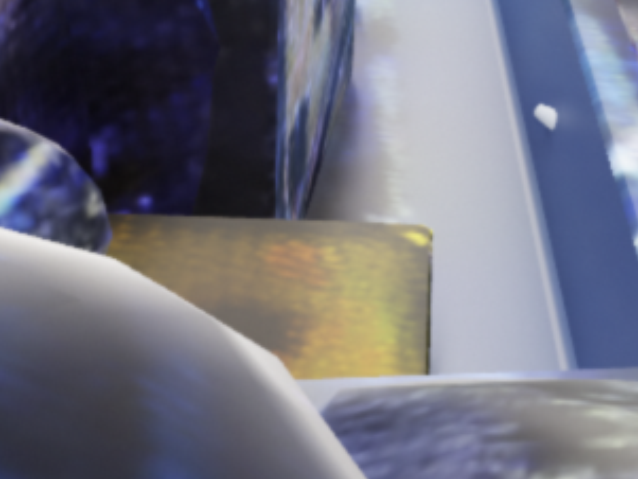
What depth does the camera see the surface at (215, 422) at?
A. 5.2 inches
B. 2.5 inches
A
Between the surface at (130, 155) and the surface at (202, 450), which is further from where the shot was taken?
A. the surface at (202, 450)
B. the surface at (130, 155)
B
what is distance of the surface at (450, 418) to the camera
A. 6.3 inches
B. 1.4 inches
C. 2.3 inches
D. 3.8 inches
A
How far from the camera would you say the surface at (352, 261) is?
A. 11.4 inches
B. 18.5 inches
A
